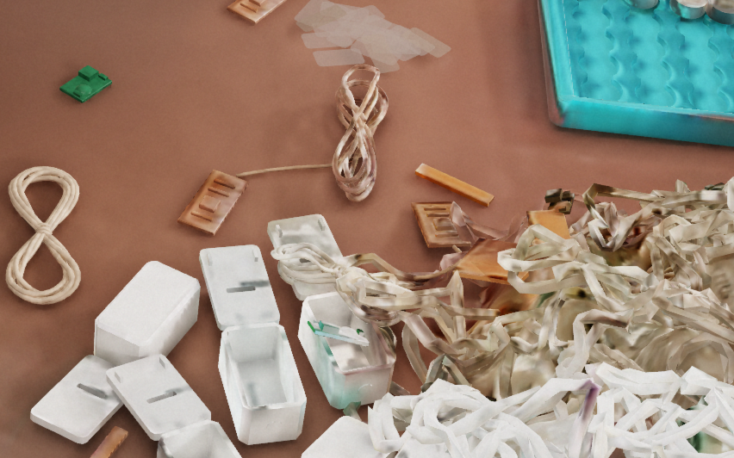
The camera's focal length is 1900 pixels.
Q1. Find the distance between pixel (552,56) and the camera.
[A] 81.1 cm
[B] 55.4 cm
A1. B

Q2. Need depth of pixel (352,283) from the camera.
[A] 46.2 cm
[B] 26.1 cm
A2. A

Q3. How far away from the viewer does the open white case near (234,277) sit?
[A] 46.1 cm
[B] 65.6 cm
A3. A

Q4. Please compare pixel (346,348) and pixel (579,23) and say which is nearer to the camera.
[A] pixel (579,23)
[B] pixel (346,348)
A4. B

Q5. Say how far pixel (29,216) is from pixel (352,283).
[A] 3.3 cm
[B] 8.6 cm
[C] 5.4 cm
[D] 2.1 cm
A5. B

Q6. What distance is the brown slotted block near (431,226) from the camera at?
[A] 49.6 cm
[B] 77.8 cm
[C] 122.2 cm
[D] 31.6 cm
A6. A

